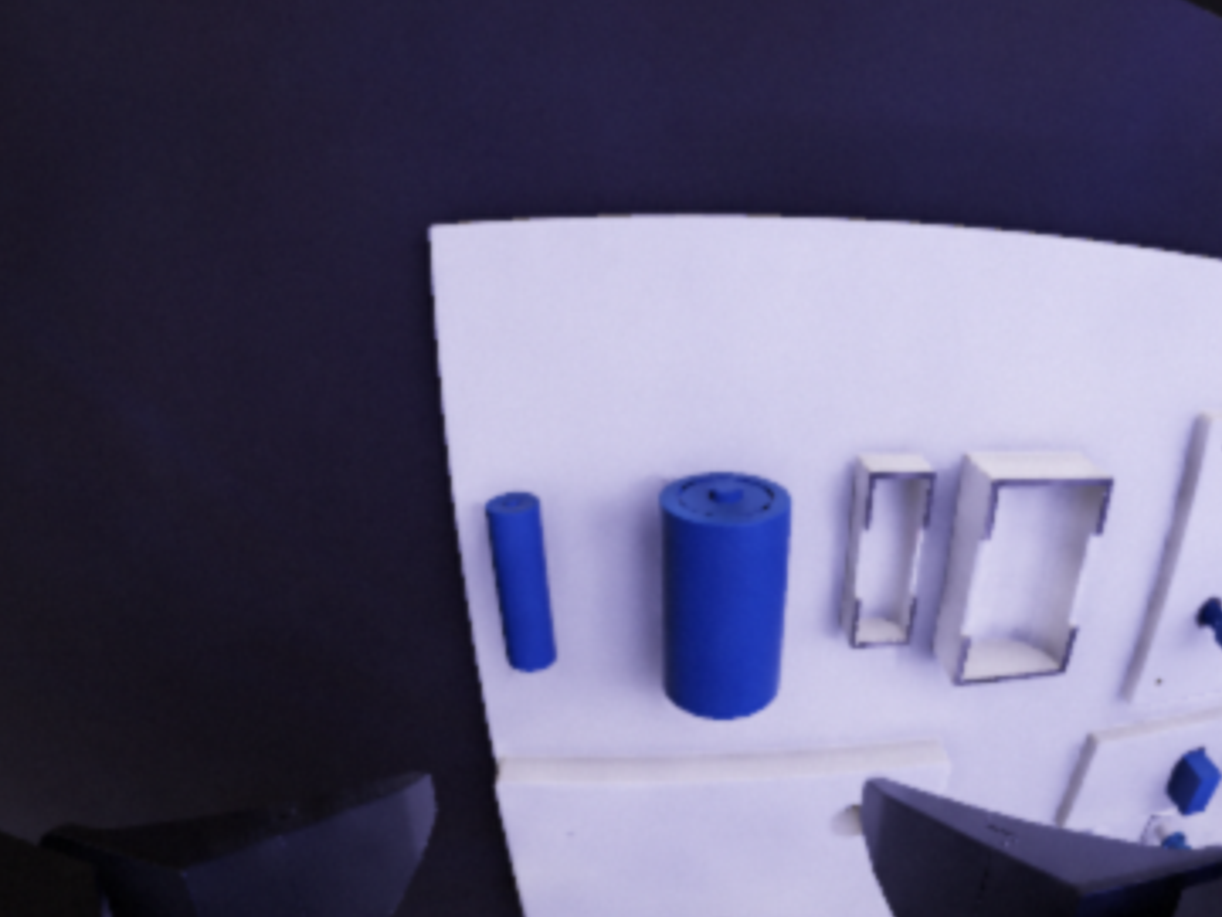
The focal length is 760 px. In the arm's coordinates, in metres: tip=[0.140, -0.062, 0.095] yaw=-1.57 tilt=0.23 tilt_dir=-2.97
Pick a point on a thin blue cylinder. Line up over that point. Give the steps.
Thin blue cylinder: pixel (521, 555)
Spot straight below the gripper: (644, 594)
Error right in the image ~ -0.032 m
Error up in the image ~ 0.021 m
Image right, in the arm's axes = (cos(yaw), sin(yaw)) = (cos(-1.57), sin(-1.57)) = (0.001, -1.000)
Image up, in the arm's axes = (-sin(yaw), cos(yaw)) = (1.000, 0.001)
Move = error right * image right + error up * image up = -0.032 * (0.001, -1.000) + 0.021 * (1.000, 0.001) = (0.021, 0.032) m
New position = tip + move = (0.140, -0.062) + (0.021, 0.032) = (0.161, -0.030) m
Distance to move = sqrt(0.021**2 + 0.032**2) = 0.038 m
Already lined up (within 0.02 m)? 0.038 >= 0.02, so no
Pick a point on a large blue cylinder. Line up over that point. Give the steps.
Large blue cylinder: pixel (714, 630)
Spot straight below the gripper: (644, 594)
Error right in the image ~ 0.017 m
Error up in the image ~ 0.009 m, ignoring height (the point only appears below the landing spot because of the viewpoint)
Image right, in the arm's axes = (cos(yaw), sin(yaw)) = (cos(-1.57), sin(-1.57)) = (0.001, -1.000)
Image up, in the arm's axes = (-sin(yaw), cos(yaw)) = (1.000, 0.001)
Move = error right * image right + error up * image up = 0.017 * (0.001, -1.000) + 0.009 * (1.000, 0.001) = (0.009, -0.017) m
New position = tip + move = (0.140, -0.062) + (0.009, -0.017) = (0.149, -0.079) m
Distance to move = sqrt(0.009**2 + (-0.017)**2) = 0.019 m
Already lined up (within 0.02 m)? 0.019 < 0.02, so yes
